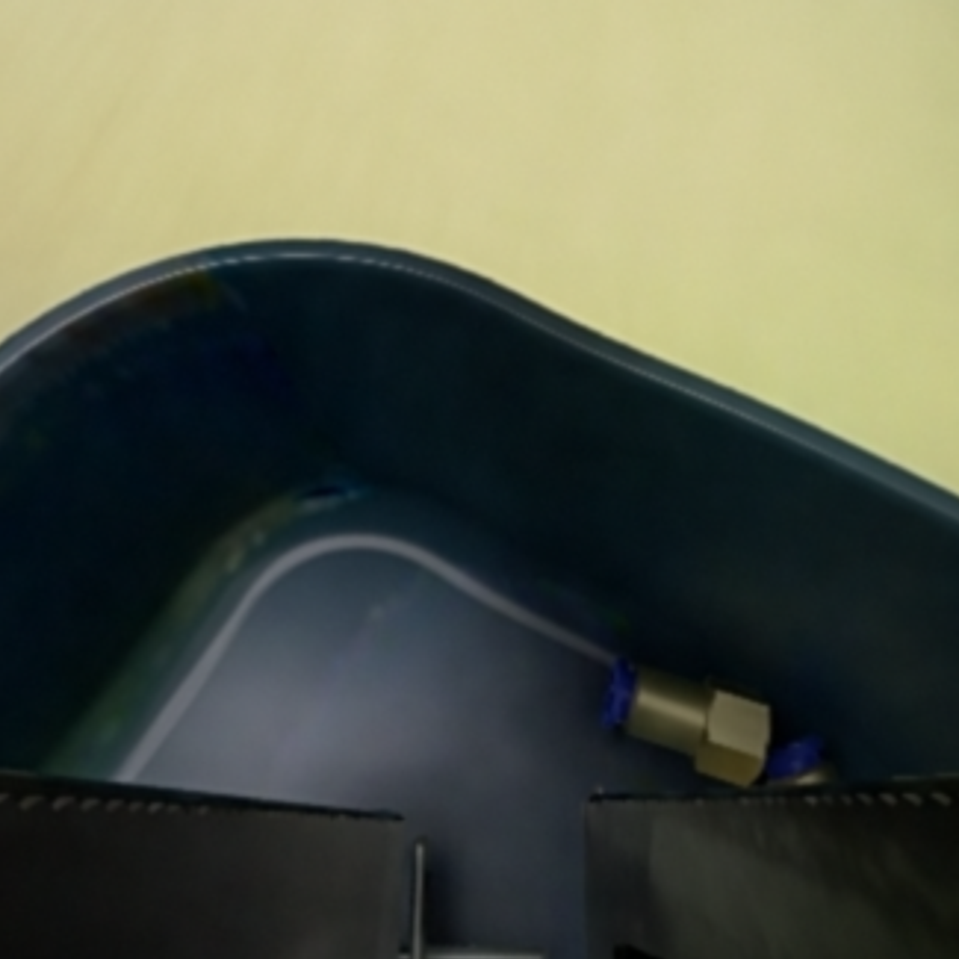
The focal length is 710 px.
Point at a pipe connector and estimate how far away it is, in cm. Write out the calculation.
Position in the image: (742, 730)
Edges: (608, 690), (767, 743)
Span in pixels = sqrt((767 - 608)^2 + (743 - 690)^2) = 168 px
Real span: about 2.7 cm
Depth = focal length * real span / span in pixels = 710 * 2.7 / 168 = 11.4 cm
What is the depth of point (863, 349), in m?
0.177
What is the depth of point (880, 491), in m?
0.085
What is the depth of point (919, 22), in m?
0.240
